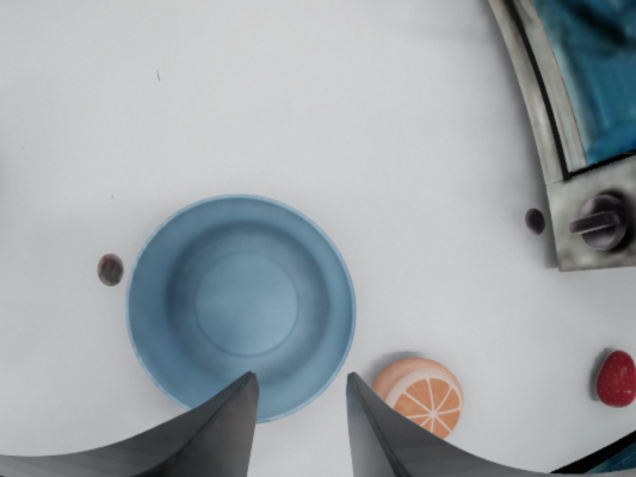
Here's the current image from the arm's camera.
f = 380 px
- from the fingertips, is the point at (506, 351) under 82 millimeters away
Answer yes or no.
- no
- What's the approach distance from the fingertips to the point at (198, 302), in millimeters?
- 83 millimeters
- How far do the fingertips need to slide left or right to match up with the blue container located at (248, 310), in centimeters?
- left: 3.6 centimeters
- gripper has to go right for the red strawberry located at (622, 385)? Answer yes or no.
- yes
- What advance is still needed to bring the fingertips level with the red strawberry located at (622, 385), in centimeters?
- 4.1 centimeters
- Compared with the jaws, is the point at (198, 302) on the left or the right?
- left
